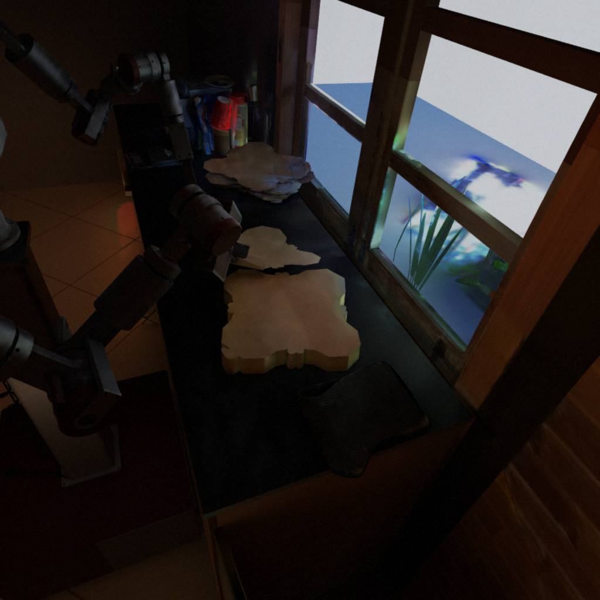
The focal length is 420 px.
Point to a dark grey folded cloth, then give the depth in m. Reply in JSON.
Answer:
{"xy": [348, 415], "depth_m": 0.805}

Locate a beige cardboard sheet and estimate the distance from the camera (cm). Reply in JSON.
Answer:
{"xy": [263, 244], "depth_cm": 120.3}

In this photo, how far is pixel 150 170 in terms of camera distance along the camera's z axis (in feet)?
5.05

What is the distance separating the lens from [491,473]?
0.88 metres

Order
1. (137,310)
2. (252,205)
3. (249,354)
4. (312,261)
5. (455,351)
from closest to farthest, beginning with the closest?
(137,310), (249,354), (455,351), (312,261), (252,205)

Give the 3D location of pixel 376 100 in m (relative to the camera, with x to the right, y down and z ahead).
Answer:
(0.206, -0.538, 1.127)

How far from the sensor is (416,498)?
1.10 m

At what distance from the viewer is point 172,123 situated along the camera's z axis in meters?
1.10

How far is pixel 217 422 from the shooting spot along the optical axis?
789 millimetres

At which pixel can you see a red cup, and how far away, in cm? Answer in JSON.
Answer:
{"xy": [220, 120], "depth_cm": 155.7}

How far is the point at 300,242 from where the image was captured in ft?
4.15

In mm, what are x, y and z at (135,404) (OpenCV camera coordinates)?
(-614, 388, 1562)

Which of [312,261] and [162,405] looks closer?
[312,261]

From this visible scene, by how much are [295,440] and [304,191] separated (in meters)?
1.17

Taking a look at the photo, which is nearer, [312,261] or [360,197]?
[312,261]

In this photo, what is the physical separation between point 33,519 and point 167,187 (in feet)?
3.66

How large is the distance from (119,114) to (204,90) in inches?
23.35

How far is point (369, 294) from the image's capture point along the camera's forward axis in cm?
110.8

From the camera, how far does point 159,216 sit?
1309 millimetres

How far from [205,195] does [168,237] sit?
2.016 feet
